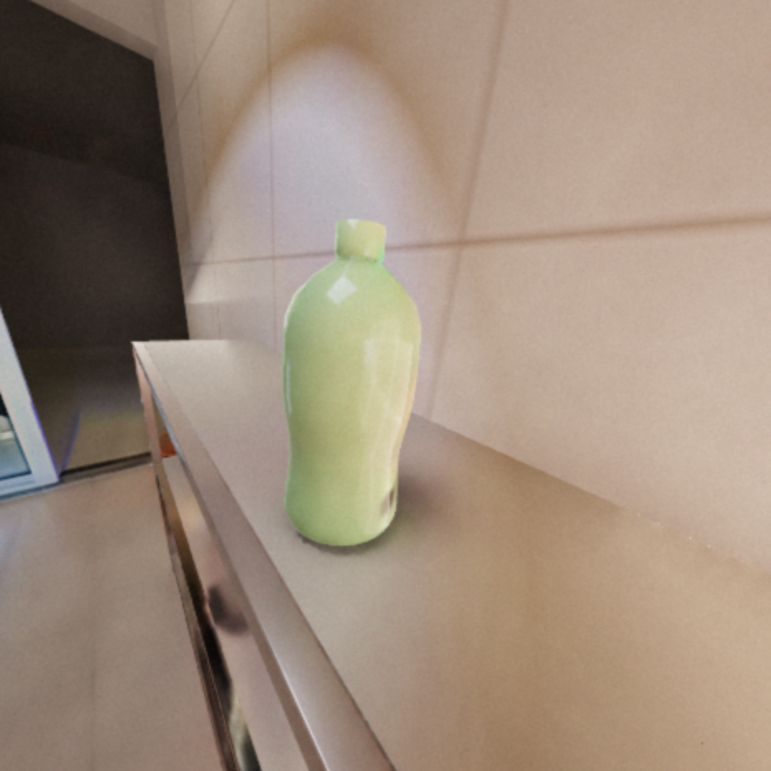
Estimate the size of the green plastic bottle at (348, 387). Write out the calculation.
Actual span ≈ 21.7 cm
Endpoints: (339, 545), (359, 219)
Apparent span = sqrt((359 - 339)^2 + (545 - 219)^2) = 327 px
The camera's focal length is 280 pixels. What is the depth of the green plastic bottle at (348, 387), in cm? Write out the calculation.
Distance = focal length * actual span / apparent span = 280 * 21.7 / 327 = 18.6 cm
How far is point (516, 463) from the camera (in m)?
0.369
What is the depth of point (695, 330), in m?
0.247
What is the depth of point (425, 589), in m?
0.195
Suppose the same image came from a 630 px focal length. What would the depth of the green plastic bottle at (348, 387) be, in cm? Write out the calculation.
Distance = focal length * actual span / apparent span = 630 * 21.7 / 327 = 41.8 cm
